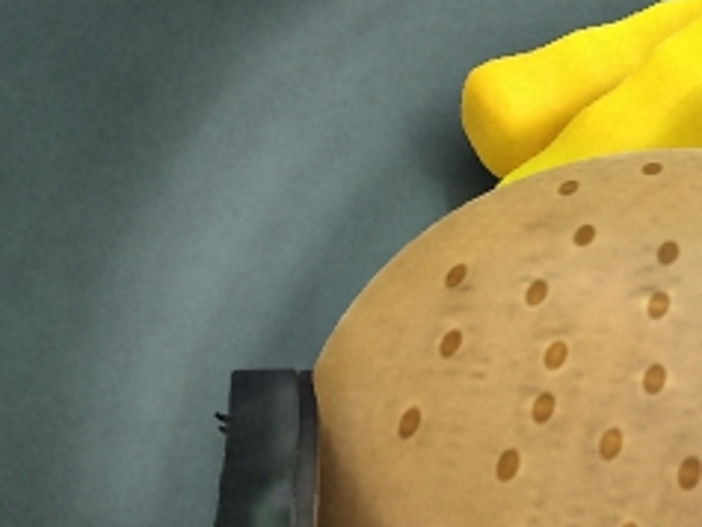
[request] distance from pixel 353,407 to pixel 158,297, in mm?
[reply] Around 84 mm.
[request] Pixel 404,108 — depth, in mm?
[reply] Around 249 mm.
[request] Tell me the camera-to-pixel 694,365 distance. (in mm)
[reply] Around 144 mm.
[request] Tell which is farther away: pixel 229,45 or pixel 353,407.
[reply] Pixel 229,45.
